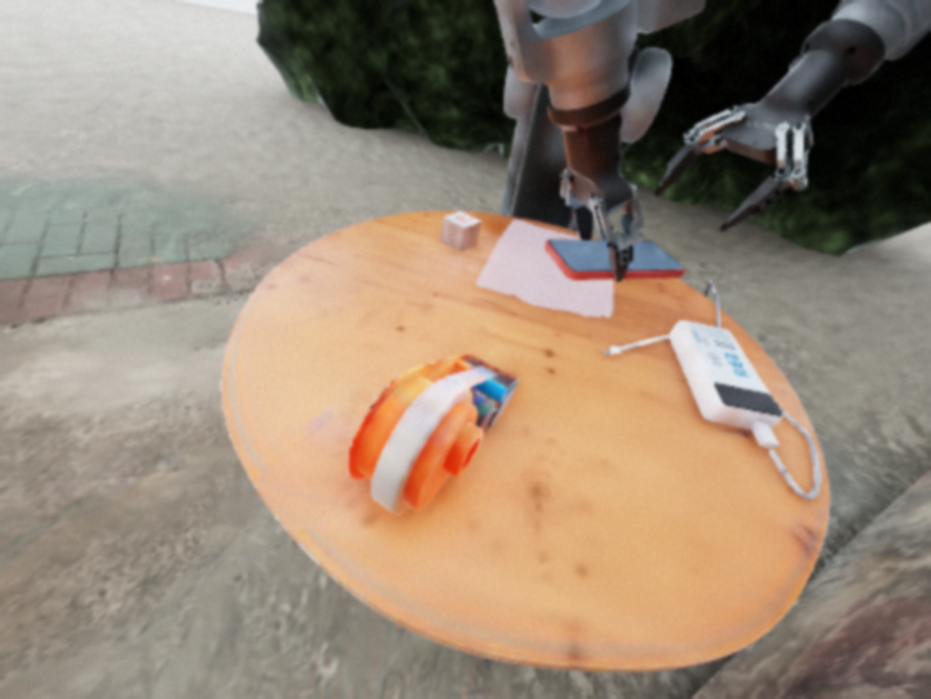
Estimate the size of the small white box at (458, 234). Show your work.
Real size ≈ 5.9 cm
Edges: (456, 248), (463, 213)
Apparent size = √((463 − 456)² + (248 − 213)²) = 36 px
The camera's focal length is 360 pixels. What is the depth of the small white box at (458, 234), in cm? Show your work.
Depth = focal length × real size / apparent size = 360 × 5.9 / 36 = 59.0 cm
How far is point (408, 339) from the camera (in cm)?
40.9
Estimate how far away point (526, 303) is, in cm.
49.9
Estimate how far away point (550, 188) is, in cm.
76.5
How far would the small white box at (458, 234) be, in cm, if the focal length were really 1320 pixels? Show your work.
Depth = focal length × real size / apparent size = 1320 × 5.9 / 36 = 216.3 cm
